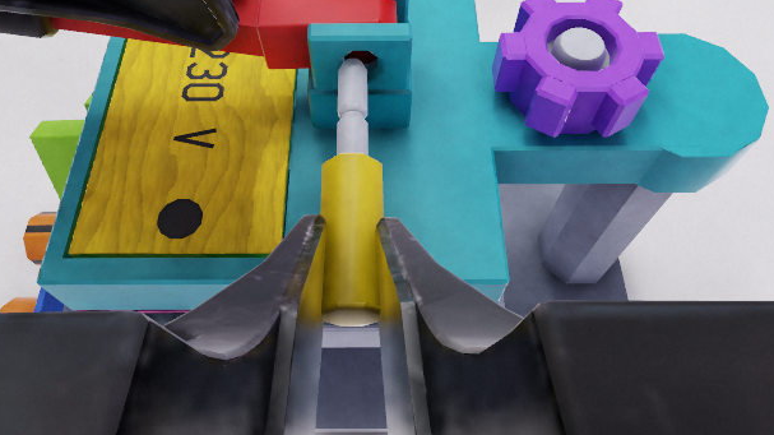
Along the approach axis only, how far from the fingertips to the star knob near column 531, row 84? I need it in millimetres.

51 mm

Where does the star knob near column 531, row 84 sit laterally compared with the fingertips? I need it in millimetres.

54 mm to the right

